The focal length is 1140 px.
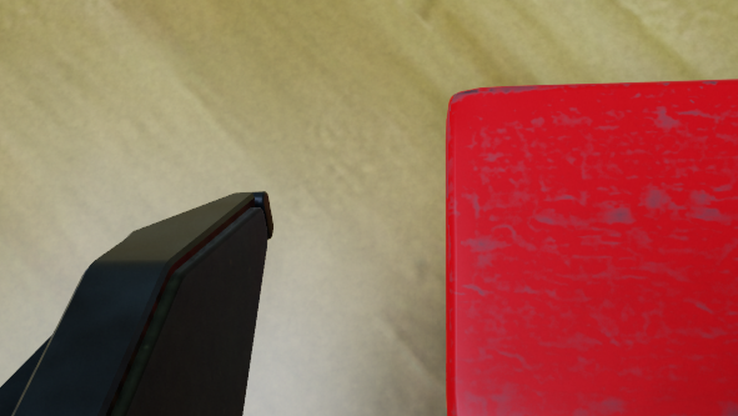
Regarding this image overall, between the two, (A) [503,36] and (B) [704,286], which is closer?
(B) [704,286]

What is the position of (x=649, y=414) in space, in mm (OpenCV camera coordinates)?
(29, 22, 118)

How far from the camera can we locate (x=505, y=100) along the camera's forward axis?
13.1 centimetres

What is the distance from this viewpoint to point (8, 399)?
9.8 cm

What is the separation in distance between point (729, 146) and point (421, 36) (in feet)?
0.22

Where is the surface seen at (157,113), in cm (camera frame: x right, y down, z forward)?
(-3.3, -1.5, 18.3)

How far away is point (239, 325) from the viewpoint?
11.7 centimetres

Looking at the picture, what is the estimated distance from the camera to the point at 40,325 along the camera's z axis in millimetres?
175

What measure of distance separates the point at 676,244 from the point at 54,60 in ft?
0.36

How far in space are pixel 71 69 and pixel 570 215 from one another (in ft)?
0.32

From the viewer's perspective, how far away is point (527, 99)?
0.13 meters

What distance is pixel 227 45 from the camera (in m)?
0.18

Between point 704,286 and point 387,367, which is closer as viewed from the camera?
point 704,286

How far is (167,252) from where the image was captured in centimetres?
10.3

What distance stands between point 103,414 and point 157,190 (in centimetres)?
9.6

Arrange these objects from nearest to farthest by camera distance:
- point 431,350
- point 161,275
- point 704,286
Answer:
1. point 161,275
2. point 704,286
3. point 431,350

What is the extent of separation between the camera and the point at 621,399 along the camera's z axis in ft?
0.39
